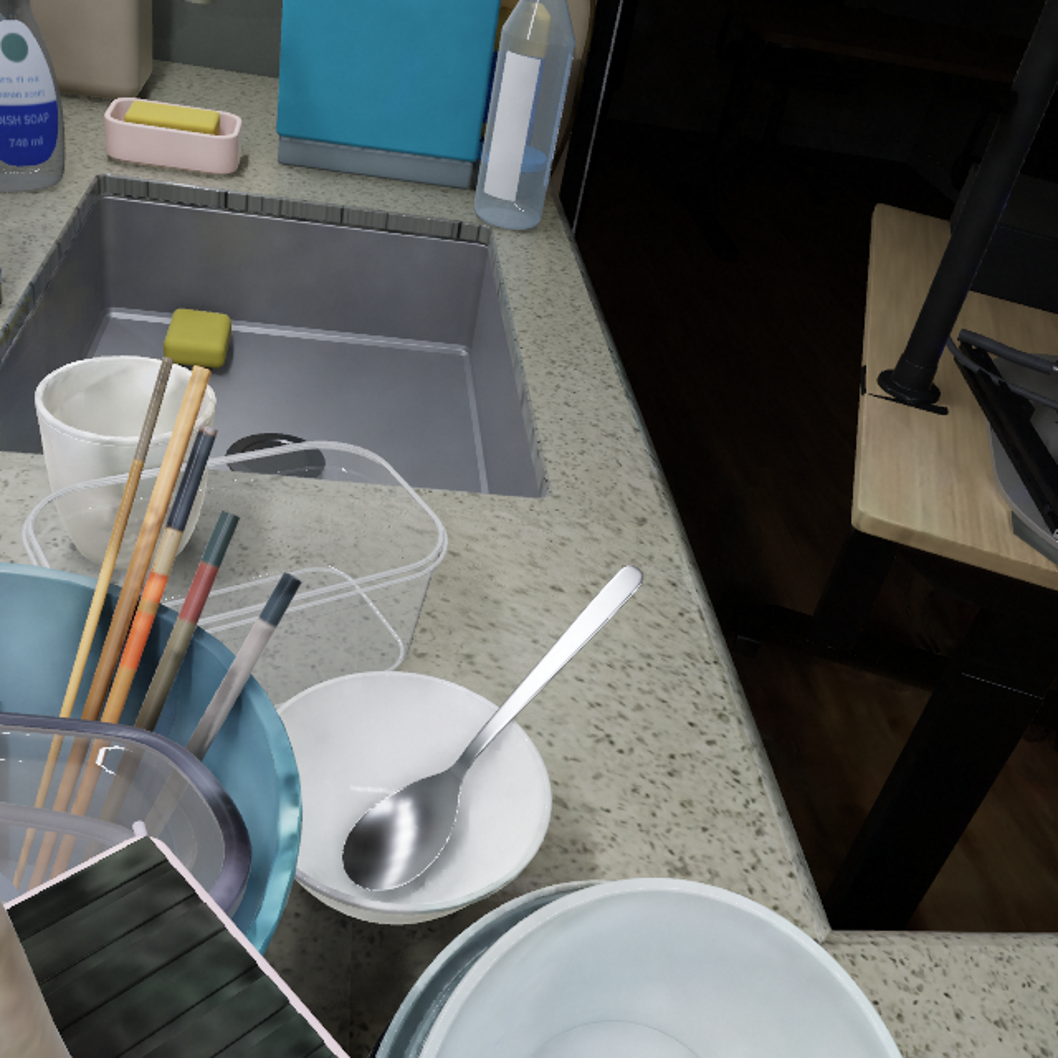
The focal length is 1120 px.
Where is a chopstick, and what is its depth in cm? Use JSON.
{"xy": [119, 695], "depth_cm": 43.5}
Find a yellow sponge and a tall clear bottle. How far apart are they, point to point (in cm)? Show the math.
Yellow sponge: at (190, 344), depth ≈ 112.1 cm
Tall clear bottle: at (506, 204), depth ≈ 116.8 cm
Gap in the image plane ≈ 35.1 cm
Depth gap = 116.8 - 112.1 = 4.7 cm
Distance = sqrt(gap in the image plane^2 + depth gap^2) = sqrt(35.1^2 + 4.7^2) = 35.4 cm
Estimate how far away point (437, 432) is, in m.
1.124
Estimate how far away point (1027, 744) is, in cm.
199.5
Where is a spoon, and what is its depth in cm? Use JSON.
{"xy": [405, 819], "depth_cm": 50.4}
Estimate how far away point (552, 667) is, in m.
0.507
